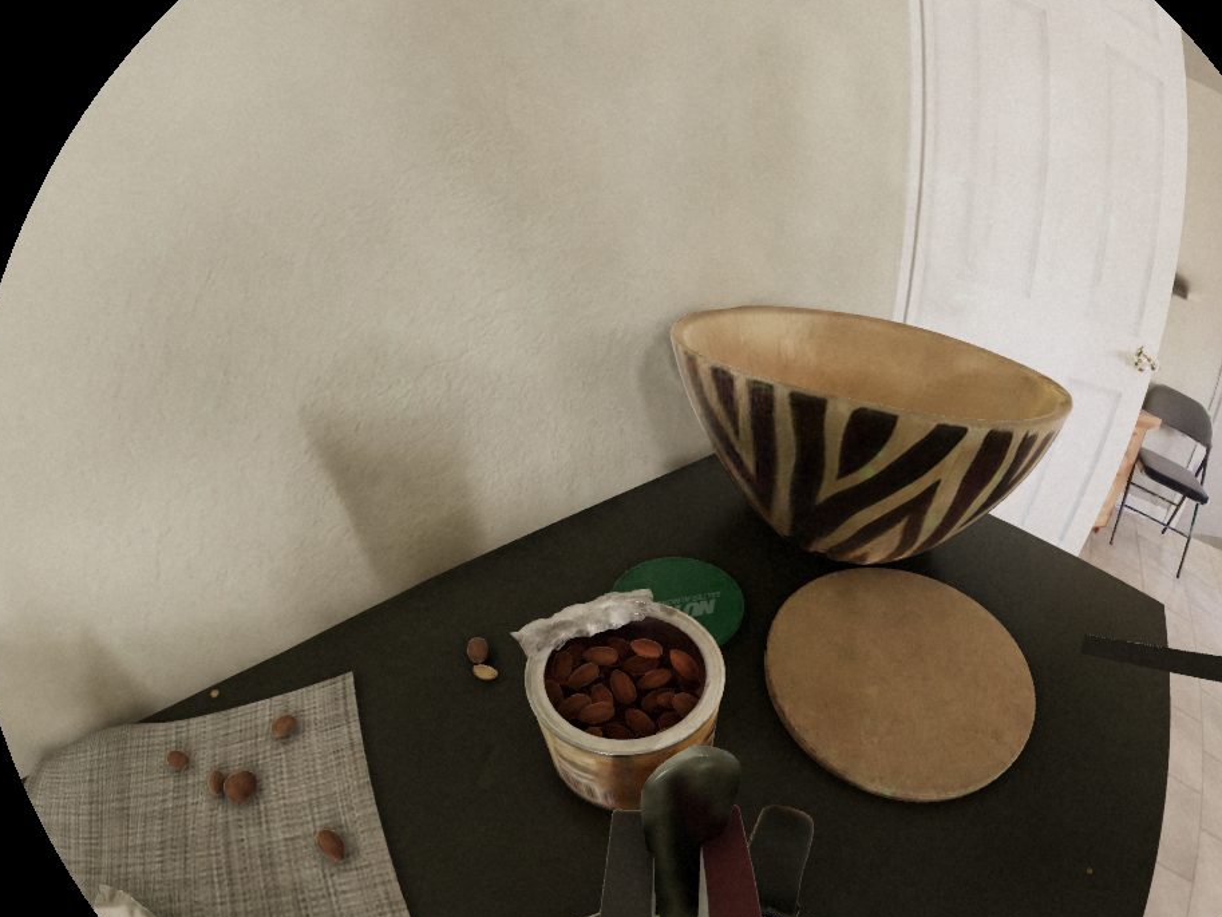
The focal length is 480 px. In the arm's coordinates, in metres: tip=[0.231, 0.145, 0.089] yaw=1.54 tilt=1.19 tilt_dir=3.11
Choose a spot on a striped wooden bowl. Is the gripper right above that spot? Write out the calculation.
Striped wooden bowl: pixel (882, 475)
Where the gripper would land: (671, 898)
Error right in the picture ≈ 0.111 m
Error up in the picture ≈ 0.178 m
Picture right, in the arm's axes = (cos(yaw), sin(yaw)) = (cos(1.54), sin(1.54)) = (0.031, 1.000)
Picture up, in the arm's axes = (-sin(yaw), cos(yaw)) = (-1.000, 0.031)
Move = error right · picture right + error up · picture up = 0.111 · (0.031, 1.000) + 0.178 · (-1.000, 0.031) = (-0.175, 0.117) m
Goal = tip + move = (0.231, 0.145) + (-0.175, 0.117) = (0.056, 0.262) m
Distance to move = √((-0.175)² + 0.117²) = 0.211 m
Lined up (within 0.02 m)? 0.211 ≥ 0.02, so no
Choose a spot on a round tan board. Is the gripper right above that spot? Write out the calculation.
Round tan board: pixel (861, 651)
Where the gripper would land: (671, 898)
Error right in the picture ≈ 0.117 m
Error up in the picture ≈ 0.151 m
Picture right, in the arm's axes = (cos(yaw), sin(yaw)) = (cos(1.54), sin(1.54)) = (0.031, 1.000)
Picture up, in the arm's axes = (-sin(yaw), cos(yaw)) = (-1.000, 0.031)
Move = error right · picture right + error up · picture up = 0.117 · (0.031, 1.000) + 0.151 · (-1.000, 0.031) = (-0.147, 0.122) m
Goal = tip + move = (0.231, 0.145) + (-0.147, 0.122) = (0.084, 0.267) m
Distance to move = √((-0.147)² + 0.122²) = 0.191 m
Lined up (within 0.02 m)? 0.191 ≥ 0.02, so no
